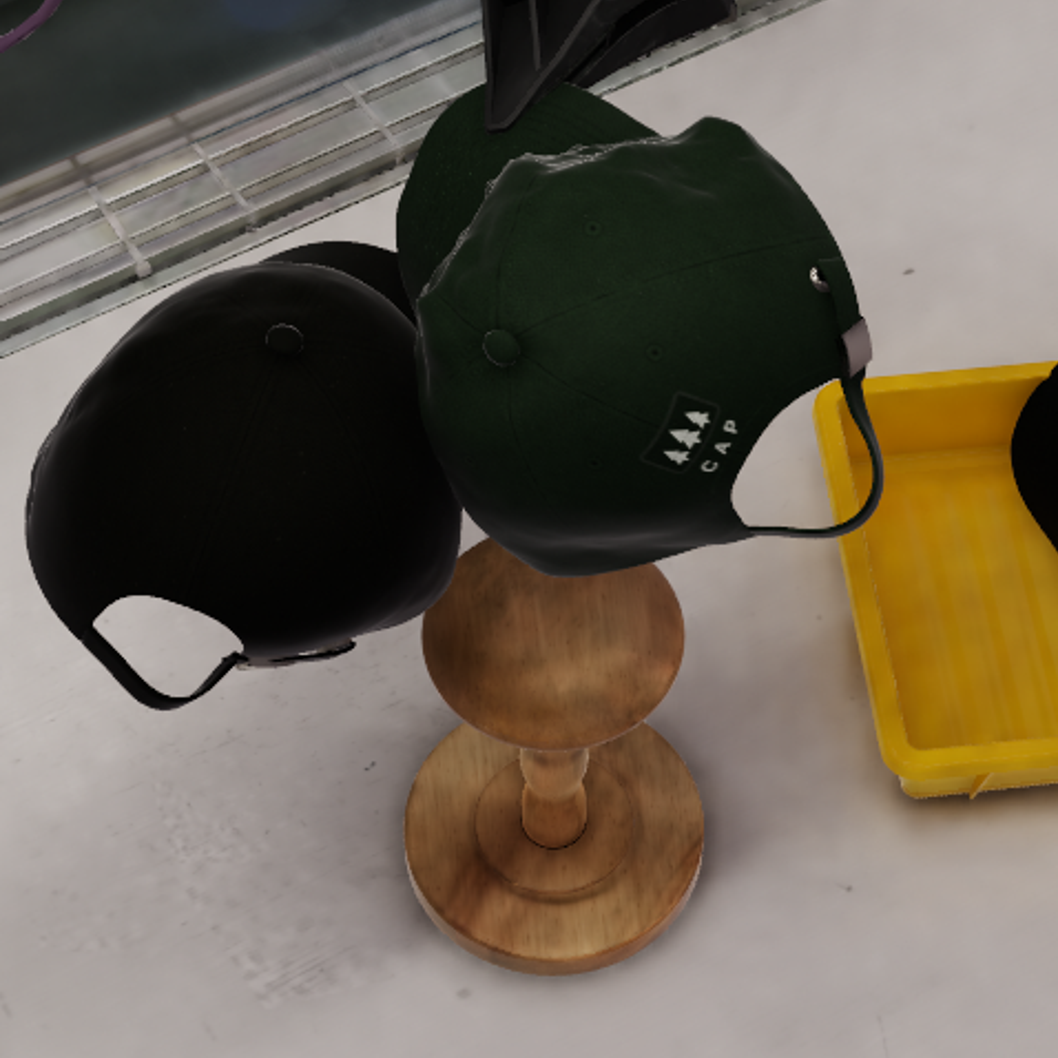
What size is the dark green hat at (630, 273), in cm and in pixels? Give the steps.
True size ~ 20.1 cm
Edge pixels: (605, 100), (671, 555)
Size in the image = sqrt((671 - 605)**2 + (555 - 100)**2) = 460 px
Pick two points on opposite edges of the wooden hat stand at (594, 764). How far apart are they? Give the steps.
True size ~ 13.5 cm
Edge pixels: (433, 749), (690, 773)
Size in the image = sqrt((690 - 433)**2 + (773 - 749)**2) = 258 px
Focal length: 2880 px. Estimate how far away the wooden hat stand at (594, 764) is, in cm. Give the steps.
Distance = focal length * true size / size in the image = 2880 * 13.5 / 258 = 150.7 cm
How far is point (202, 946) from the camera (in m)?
1.474
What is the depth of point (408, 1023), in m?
1.458
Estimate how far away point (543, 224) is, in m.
1.113
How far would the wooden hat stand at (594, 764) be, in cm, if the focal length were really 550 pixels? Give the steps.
Distance = focal length * true size / size in the image = 550 * 13.5 / 258 = 28.8 cm
